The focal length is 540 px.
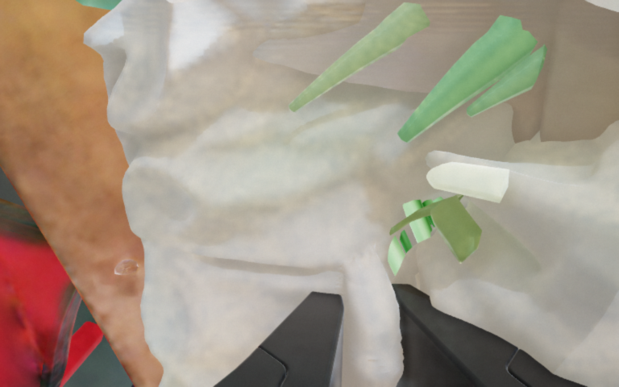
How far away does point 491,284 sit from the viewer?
0.276 ft

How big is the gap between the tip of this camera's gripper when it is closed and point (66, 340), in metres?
0.357

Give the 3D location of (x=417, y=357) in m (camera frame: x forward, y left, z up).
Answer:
(0.085, -0.017, -0.026)

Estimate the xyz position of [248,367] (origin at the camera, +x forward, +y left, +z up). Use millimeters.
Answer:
(67, 8, -22)

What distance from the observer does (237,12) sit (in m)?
0.083

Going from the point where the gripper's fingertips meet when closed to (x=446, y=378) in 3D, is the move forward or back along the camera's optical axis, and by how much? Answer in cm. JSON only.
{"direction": "back", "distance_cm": 3.6}

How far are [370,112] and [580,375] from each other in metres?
0.051

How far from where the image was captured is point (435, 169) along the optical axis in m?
0.087

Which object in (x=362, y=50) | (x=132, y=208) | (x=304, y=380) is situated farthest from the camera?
(x=132, y=208)

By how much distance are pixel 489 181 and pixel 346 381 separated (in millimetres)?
44

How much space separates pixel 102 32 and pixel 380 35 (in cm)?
4.4

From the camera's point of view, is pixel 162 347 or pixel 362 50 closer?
pixel 362 50

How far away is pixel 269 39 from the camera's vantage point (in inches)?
3.46

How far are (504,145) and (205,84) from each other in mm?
54

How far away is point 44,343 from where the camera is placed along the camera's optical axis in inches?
14.82

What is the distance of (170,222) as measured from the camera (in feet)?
0.354

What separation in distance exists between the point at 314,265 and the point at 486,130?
3.9cm

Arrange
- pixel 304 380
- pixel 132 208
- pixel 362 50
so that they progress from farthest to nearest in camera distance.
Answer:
pixel 132 208 > pixel 362 50 > pixel 304 380

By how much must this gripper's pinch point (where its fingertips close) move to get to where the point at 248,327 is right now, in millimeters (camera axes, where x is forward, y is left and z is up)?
(1, 22, -4)

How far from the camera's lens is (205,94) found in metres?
0.091

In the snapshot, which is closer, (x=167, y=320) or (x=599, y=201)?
(x=599, y=201)

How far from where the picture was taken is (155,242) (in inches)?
4.45

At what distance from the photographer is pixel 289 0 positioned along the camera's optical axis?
0.264ft

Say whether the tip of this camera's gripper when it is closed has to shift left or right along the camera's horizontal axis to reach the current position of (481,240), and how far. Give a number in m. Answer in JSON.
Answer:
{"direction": "right", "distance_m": 0.019}

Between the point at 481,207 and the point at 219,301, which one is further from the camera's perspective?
the point at 219,301

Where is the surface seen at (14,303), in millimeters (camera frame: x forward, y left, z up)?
(372, 203, -76)

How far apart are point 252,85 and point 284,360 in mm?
47
